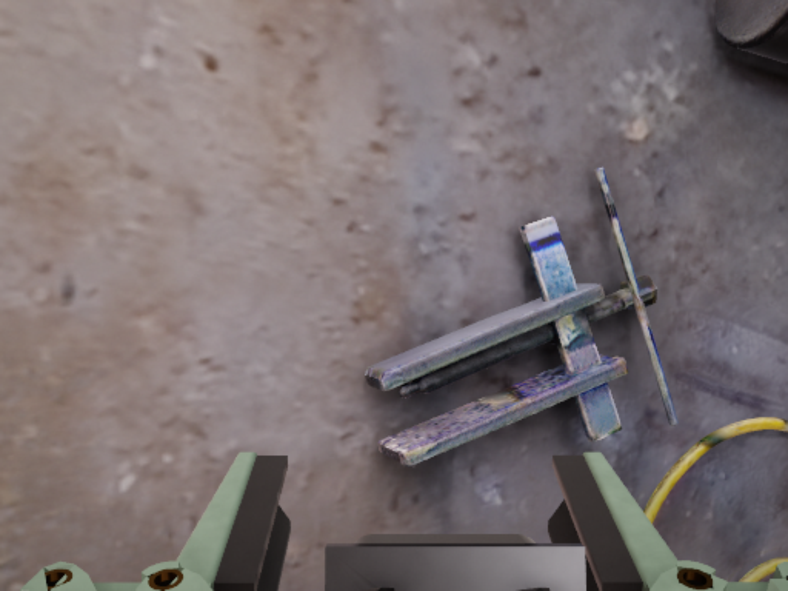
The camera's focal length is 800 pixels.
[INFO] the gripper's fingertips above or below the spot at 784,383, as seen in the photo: below
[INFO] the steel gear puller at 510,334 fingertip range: 121 millimetres
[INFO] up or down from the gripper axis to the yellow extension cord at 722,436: down
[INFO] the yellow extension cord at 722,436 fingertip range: 237 millimetres
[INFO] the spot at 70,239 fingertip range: 150 millimetres
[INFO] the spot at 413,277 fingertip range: 129 millimetres
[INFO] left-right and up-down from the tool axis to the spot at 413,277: 1 millimetre to the right; 18 millimetres up
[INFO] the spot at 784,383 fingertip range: 277 millimetres
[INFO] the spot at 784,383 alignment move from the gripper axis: 191 millimetres right, 56 millimetres down
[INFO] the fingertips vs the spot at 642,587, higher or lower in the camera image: higher
